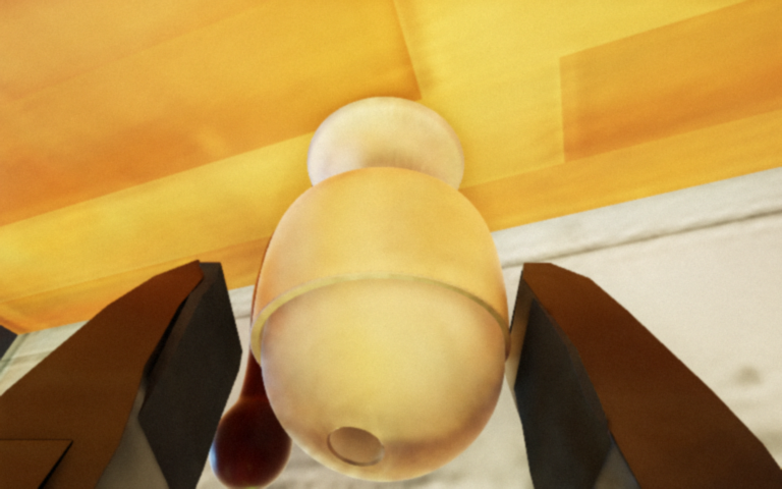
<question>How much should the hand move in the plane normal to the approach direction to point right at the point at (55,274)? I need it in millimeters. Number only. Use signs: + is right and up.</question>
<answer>-115, -32</answer>
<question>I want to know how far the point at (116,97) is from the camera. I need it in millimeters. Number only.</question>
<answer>103</answer>
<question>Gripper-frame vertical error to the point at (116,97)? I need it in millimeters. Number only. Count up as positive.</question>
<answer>32</answer>
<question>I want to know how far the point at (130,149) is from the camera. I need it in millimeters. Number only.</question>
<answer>114</answer>
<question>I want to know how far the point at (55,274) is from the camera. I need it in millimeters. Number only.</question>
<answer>151</answer>
